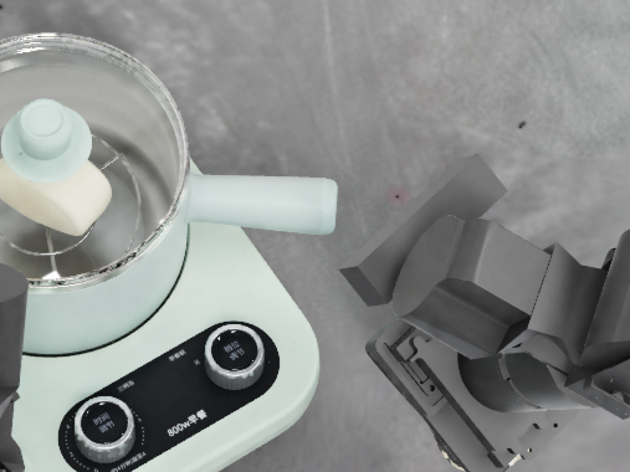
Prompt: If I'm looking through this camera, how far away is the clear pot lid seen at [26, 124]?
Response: The clear pot lid seen at [26, 124] sits about 1.91 metres away.

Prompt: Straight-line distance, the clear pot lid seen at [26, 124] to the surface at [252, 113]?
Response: approx 0.25 metres

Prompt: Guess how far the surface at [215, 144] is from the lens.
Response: It's about 2.12 metres away.

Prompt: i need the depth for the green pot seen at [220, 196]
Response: Depth: 1.96 metres.

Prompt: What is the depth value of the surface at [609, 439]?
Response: 2.03 metres, roughly.

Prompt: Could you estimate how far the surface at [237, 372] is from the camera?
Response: Roughly 1.97 metres.

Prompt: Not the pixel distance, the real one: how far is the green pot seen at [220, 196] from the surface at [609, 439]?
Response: Roughly 0.27 metres.

